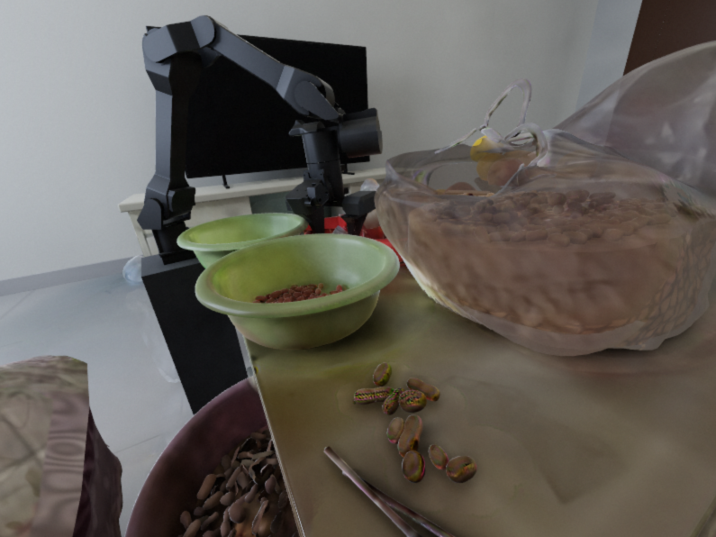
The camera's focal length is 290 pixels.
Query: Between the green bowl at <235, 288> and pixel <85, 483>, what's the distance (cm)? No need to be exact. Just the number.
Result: 34
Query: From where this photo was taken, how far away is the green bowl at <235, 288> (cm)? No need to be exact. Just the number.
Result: 38
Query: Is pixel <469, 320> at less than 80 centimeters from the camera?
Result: Yes.
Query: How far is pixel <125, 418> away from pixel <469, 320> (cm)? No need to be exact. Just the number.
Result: 96
